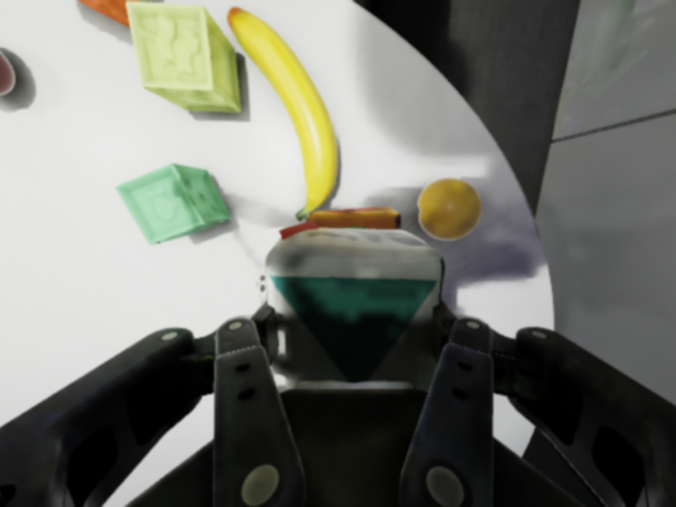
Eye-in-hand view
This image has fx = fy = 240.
Depth comparison between the yellow banana at pixel (294,81) and the spot at (561,307): which is farther?
A. the spot at (561,307)
B. the yellow banana at pixel (294,81)
A. the spot at (561,307)
For this image, determine the depth of the yellow orange fruit at pixel (448,219).
A. 10 cm
B. 21 cm
B. 21 cm
checking depth order, the light green cube at pixel (179,69) or the spot at (258,81) nearer the camera?
A. the spot at (258,81)
B. the light green cube at pixel (179,69)
B. the light green cube at pixel (179,69)
